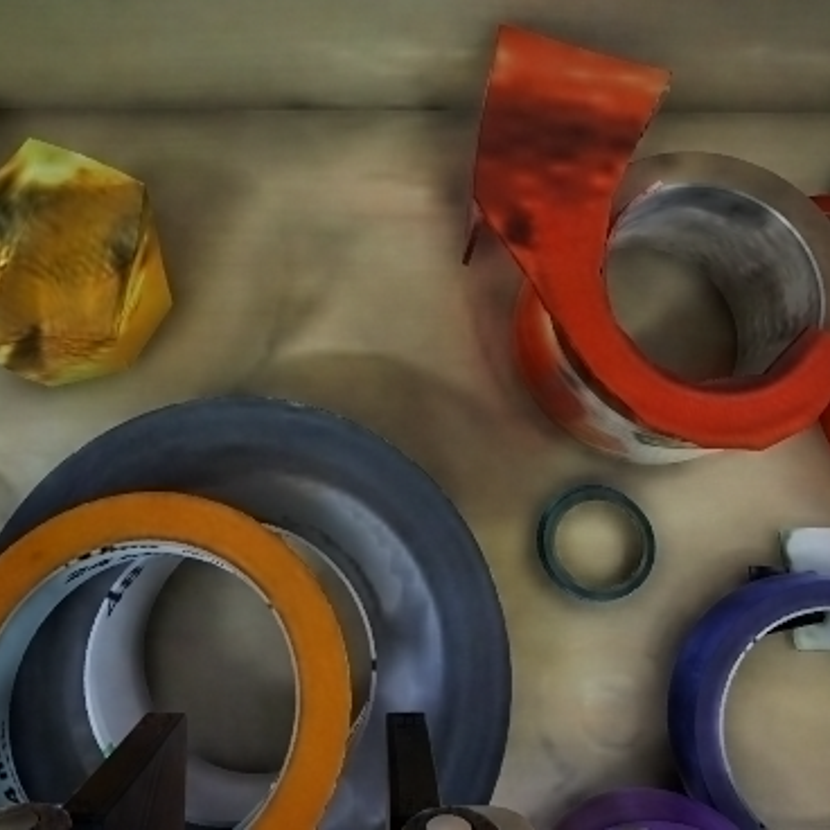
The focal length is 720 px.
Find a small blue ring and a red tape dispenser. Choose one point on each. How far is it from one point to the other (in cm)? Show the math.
Small blue ring: at (546, 553), depth: about 24.2 cm
Red tape dispenser: at (533, 122), depth: about 22.3 cm
Offset in the image plane: about 13.7 cm
Depth offset = 24.2 - 22.3 = 1.9 cm
Straight-line distance = sqrt(offset in the image plane^2 + depth offset^2) = sqrt(13.7^2 + 1.9^2) = 13.8 cm
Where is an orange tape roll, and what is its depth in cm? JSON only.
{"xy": [1, 607], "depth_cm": 17.9}
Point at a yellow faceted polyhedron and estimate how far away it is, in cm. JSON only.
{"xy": [55, 251], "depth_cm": 22.1}
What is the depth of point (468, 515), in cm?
25.1
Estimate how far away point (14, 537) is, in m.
0.20
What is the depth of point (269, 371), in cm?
26.2
